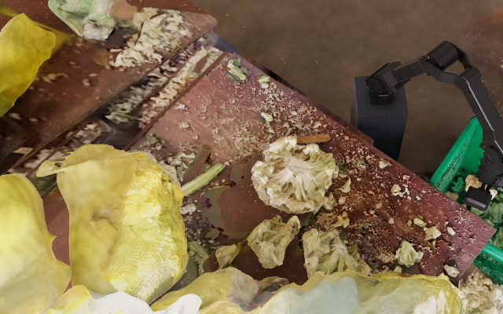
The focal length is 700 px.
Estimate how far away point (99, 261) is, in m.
1.566
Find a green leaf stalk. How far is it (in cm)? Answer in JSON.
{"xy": [209, 173], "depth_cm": 190.9}
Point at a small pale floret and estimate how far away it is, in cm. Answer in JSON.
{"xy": [405, 253], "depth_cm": 173.0}
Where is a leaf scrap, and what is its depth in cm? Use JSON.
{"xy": [240, 74], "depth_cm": 206.1}
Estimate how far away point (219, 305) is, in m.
1.500
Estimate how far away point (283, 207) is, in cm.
177.0
